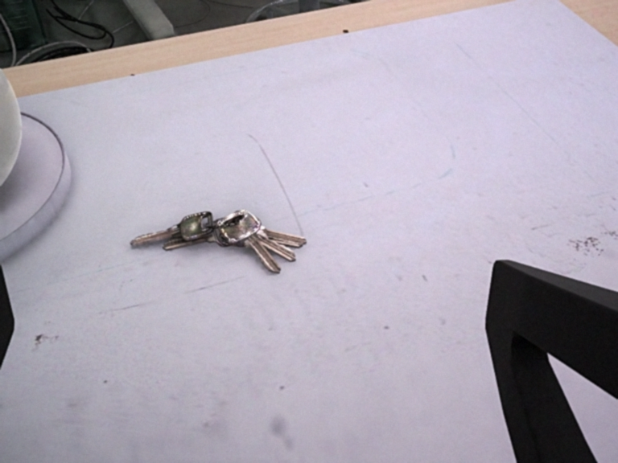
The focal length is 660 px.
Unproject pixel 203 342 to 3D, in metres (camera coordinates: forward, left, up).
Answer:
(0.364, 0.058, -0.061)

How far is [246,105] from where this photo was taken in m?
0.518

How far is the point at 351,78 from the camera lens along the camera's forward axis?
0.542 meters

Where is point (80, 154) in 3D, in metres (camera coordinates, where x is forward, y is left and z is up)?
(0.478, 0.165, 0.055)

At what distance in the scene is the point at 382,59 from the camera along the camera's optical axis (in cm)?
56.2

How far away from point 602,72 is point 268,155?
0.288m

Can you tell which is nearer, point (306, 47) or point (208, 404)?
point (208, 404)

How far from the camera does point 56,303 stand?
38.4 cm

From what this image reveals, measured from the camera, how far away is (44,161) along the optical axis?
45.2 cm

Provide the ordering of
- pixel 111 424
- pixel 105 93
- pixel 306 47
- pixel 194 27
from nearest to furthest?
pixel 111 424 → pixel 105 93 → pixel 306 47 → pixel 194 27

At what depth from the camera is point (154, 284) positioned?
39.3 cm

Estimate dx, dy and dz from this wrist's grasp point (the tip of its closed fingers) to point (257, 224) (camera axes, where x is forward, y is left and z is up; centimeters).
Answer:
(29.8, 2.1, 1.5)

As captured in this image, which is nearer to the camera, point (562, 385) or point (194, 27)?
point (562, 385)

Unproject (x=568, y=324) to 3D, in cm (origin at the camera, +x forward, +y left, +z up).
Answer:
(8.4, -3.3, -1.2)

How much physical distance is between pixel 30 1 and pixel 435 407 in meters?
1.628

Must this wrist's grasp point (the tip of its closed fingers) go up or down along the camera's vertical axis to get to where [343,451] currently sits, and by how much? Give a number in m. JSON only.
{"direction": "down", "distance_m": 0.095}

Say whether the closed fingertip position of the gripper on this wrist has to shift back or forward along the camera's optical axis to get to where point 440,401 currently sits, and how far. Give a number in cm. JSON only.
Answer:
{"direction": "forward", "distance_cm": 21.9}

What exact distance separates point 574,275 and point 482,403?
0.109 meters

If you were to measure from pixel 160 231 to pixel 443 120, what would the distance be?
22.7cm

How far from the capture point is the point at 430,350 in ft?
1.177

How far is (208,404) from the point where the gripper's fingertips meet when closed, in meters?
0.236

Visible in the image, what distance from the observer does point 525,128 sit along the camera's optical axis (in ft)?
1.618

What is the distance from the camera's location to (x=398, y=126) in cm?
49.6

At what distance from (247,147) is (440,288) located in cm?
18.0

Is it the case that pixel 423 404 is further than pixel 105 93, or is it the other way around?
pixel 105 93

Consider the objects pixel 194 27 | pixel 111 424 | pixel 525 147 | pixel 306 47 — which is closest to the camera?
pixel 111 424

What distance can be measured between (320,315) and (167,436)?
10.5 cm
